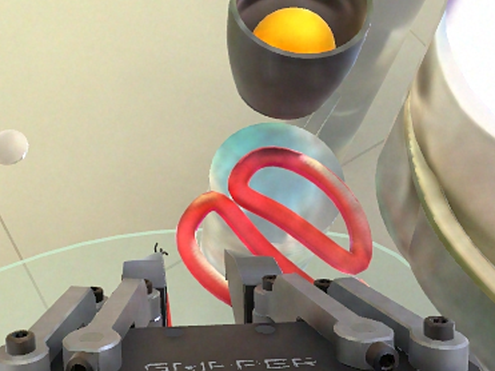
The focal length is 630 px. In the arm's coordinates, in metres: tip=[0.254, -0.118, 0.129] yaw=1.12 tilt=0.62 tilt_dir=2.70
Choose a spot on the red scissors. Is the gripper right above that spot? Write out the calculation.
Red scissors: at (208, 278)
Where the gripper would land: (188, 286)
Gap right in the picture ≈ 0.008 m
Gap up in the picture ≈ 0.000 m
Picture right, in the arm's axes = (cos(yaw), sin(yaw)) = (cos(1.12), sin(1.12)) = (0.436, 0.900)
Picture up, in the arm's axes = (-sin(yaw), cos(yaw)) = (-0.900, 0.436)
Move = gap right × picture right + gap up × picture up = 0.008 × (0.436, 0.900) + 0.000 × (-0.900, 0.436) = (0.003, 0.007) m
New position = tip + move = (0.254, -0.118) + (0.003, 0.007) = (0.257, -0.111) m
Distance to move = √(0.003² + 0.007²) = 0.008 m
Lined up (within 0.02 m)? 0.008 < 0.02, so yes
